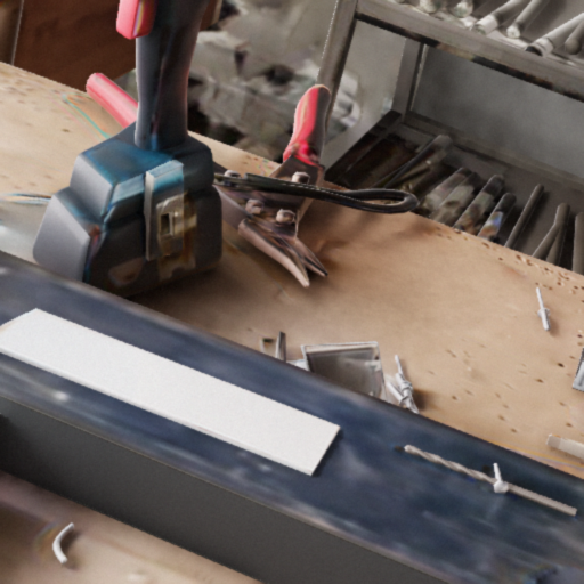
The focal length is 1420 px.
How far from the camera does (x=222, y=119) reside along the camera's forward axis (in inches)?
96.09

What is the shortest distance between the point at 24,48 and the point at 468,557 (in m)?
1.067

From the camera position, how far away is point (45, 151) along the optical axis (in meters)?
0.943

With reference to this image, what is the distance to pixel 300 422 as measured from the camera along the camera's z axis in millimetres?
677

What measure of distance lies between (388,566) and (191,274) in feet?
0.922

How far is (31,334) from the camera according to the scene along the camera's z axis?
27.25 inches

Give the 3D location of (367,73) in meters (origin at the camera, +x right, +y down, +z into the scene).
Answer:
(0.123, -0.353, 2.291)

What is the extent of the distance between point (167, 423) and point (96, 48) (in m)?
1.121

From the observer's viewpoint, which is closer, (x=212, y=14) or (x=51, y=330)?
(x=51, y=330)

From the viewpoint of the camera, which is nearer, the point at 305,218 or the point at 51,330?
the point at 51,330

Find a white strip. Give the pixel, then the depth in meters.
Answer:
(257, 421), 0.671 meters

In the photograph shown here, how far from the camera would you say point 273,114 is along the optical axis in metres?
2.396

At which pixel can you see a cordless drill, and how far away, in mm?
(167, 228), 819 mm

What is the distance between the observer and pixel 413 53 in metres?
2.104

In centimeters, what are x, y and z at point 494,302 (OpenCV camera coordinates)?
(12.8, 0.7, 89.7)

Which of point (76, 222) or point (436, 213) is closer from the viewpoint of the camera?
point (76, 222)

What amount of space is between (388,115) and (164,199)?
1.368 m

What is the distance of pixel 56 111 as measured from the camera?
3.258 ft

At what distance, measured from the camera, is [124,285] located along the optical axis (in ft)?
2.648
